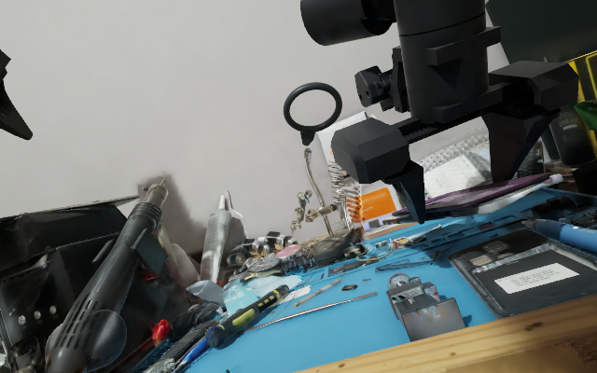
Prompt: How far from the camera would you say the glue tube at (215, 227) is? Tell me briefly.
Response: Close to 57.1 centimetres.

Prompt: How far off is the black box at (99, 223) from whoever took this picture? Tell me briefly.
Response: Somewhere near 40.0 centimetres.

Prompt: the black hot air gun at (91, 319) further than 50 centimetres from cam
Answer yes or no.
Response: No.

Prompt: Distance from camera: which is greater, point (467, 279) or point (103, 261)? Tell me briefly.
Response: Looks like point (103, 261).

Prompt: Please tell me the depth of point (330, 352) as seen from the camera. Tell me briefly.
Response: Around 23.5 centimetres.

Prompt: Give me the depth of point (462, 26). Answer in a sentence.
Response: Point (462, 26) sits about 22.0 centimetres away.

